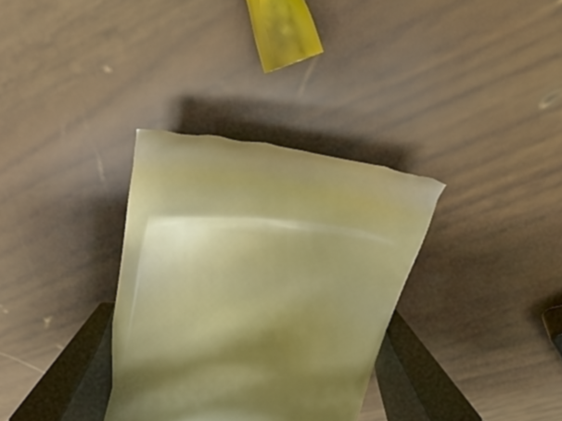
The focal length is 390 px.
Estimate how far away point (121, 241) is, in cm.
13.0
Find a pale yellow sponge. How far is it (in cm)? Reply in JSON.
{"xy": [222, 275], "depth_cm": 9.6}
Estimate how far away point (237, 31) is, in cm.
10.3
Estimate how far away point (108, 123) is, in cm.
11.5
